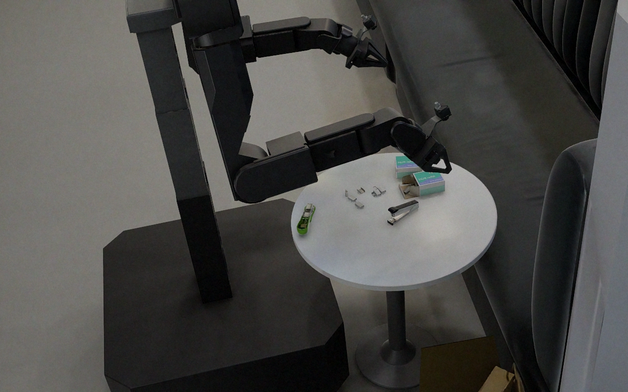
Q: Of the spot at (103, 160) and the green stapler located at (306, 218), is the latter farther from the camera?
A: No
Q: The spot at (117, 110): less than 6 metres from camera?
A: Yes
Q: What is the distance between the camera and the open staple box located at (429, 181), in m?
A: From the viewpoint of this photo, the open staple box located at (429, 181) is 2.06 metres away.
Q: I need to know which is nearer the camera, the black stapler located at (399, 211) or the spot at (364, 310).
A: Depth-wise, of the black stapler located at (399, 211) and the spot at (364, 310), the nearer is the black stapler located at (399, 211).
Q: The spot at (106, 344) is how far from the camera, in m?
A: In camera coordinates, the spot at (106, 344) has a depth of 2.15 metres.
